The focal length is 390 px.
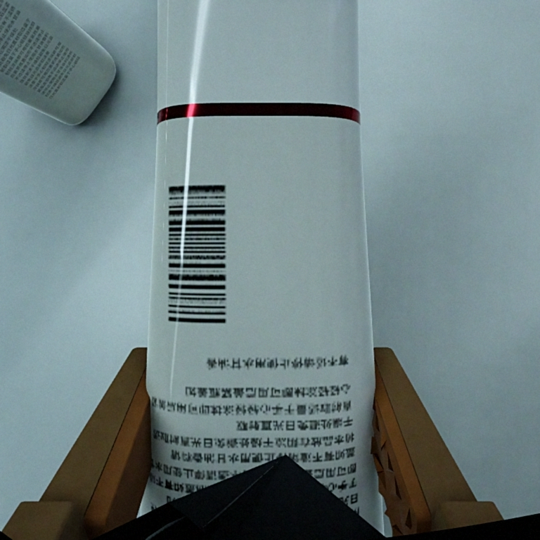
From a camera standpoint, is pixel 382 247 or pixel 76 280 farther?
pixel 76 280

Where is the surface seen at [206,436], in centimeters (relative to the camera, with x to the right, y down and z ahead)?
(-1.1, 2.9, 6.7)

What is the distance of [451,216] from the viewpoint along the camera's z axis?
0.151 metres

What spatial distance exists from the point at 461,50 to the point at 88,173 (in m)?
0.166

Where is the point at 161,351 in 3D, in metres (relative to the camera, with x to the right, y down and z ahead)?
(-0.019, 0.014, 0.068)

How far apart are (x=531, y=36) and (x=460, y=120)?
0.124 ft

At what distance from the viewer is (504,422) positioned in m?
0.148

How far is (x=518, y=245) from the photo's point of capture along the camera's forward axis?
0.481 feet

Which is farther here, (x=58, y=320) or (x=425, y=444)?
(x=58, y=320)

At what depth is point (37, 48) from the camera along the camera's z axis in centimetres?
13.9

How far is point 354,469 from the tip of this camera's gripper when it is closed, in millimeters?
26

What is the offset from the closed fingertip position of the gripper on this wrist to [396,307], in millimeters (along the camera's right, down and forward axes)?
(52, -8, 70)

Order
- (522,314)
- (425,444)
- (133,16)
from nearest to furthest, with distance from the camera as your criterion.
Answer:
(425,444)
(522,314)
(133,16)

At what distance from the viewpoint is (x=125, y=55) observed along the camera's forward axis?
177 mm

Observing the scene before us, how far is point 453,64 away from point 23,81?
161 mm

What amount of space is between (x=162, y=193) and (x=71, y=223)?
0.141m

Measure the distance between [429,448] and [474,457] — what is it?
114 millimetres

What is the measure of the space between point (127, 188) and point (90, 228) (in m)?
0.026

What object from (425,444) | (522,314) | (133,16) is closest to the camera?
(425,444)

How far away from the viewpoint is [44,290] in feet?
0.616

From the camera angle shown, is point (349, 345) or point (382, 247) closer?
point (349, 345)

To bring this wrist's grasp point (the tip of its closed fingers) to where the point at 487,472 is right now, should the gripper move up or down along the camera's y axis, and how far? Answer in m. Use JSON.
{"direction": "down", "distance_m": 0.055}

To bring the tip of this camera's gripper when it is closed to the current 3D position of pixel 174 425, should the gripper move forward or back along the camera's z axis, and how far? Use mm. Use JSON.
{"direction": "back", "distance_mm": 17}

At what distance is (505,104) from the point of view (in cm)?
14.7

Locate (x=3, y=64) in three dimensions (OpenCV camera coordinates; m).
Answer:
(-0.091, -0.070, 0.134)

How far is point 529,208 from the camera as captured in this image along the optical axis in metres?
0.146

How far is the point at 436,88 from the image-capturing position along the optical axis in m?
0.151
